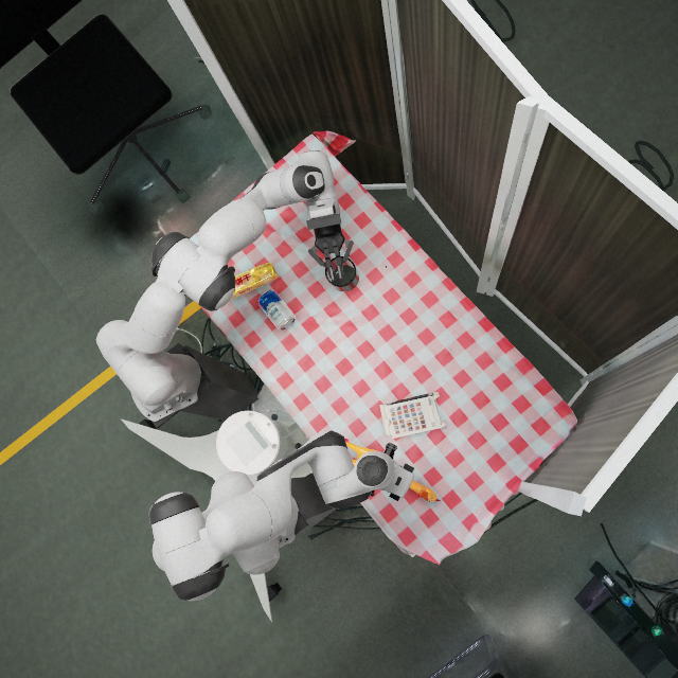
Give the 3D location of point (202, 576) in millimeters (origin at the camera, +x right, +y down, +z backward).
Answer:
(-268, 469, -1505)

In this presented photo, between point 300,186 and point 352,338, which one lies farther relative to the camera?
point 352,338

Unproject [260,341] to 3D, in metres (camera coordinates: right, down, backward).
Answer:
(-0.237, 0.008, -2.291)

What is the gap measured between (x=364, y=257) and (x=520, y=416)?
0.651 metres

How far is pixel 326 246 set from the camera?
209.6 centimetres

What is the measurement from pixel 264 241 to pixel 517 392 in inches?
34.69

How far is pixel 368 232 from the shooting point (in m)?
2.309

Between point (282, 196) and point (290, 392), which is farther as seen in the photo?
point (290, 392)

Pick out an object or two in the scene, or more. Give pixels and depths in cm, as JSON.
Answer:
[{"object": "yellow snack package", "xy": [243, 283], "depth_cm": 228.1}, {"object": "white card box", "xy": [413, 418], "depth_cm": 218.8}]

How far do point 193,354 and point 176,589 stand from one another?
0.951 meters

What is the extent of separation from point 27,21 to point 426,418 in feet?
6.402

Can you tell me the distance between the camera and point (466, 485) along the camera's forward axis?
2150 millimetres

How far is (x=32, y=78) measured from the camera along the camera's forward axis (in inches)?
111.11

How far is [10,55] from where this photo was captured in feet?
8.965

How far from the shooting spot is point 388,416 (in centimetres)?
219.9

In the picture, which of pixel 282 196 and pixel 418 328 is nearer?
pixel 282 196

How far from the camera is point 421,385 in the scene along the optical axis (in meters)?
2.211

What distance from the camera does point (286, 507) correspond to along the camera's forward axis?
1.596m
